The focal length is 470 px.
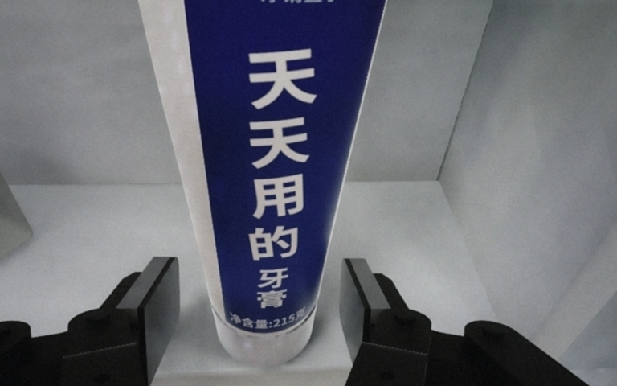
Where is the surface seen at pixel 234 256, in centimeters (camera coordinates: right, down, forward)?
(-1.9, 1.6, 11.9)

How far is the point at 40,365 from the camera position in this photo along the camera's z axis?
9.5 centimetres

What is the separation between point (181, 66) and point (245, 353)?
0.319ft

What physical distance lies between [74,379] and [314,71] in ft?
0.22

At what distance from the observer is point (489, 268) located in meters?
0.18

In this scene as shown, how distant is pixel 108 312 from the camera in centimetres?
10.4

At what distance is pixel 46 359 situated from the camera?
9.7 centimetres

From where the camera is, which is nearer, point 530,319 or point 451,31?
point 530,319

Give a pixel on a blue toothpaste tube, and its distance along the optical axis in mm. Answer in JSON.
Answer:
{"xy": [261, 223], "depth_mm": 110}

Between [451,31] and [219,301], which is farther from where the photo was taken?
[451,31]

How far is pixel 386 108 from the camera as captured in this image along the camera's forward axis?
0.653 ft

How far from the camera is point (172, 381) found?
0.513 feet

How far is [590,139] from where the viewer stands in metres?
0.12

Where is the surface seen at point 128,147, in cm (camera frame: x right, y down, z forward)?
(-7.7, -1.9, 20.3)

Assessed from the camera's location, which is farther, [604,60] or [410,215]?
[410,215]

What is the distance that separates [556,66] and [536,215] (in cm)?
4.5

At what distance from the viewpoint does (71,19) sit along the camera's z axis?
16.3cm

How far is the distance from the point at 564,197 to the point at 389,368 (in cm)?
8.5
